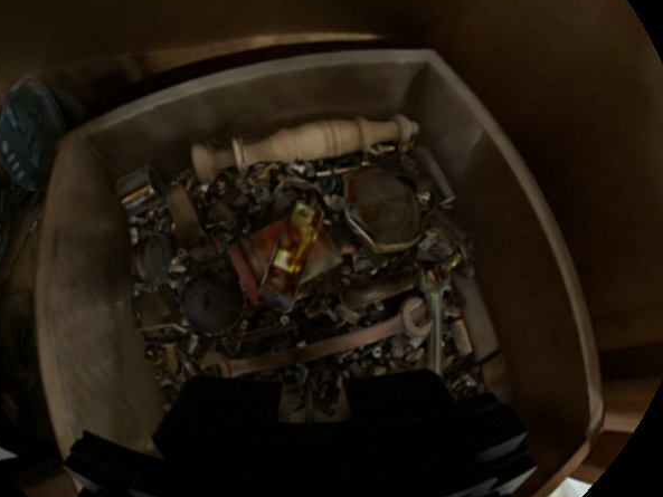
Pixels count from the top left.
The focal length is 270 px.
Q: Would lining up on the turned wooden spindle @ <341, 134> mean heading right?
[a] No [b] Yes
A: b
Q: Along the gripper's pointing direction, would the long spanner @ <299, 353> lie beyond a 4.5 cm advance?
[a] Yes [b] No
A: b
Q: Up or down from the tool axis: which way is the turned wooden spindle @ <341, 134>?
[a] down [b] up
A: b
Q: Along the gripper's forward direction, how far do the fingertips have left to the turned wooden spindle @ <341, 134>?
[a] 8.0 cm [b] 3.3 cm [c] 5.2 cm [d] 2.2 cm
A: a
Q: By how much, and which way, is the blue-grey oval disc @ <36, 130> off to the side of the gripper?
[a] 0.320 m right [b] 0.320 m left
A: b
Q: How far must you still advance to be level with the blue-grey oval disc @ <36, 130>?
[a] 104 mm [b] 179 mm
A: a
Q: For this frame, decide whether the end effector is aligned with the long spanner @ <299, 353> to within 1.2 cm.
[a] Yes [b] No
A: b
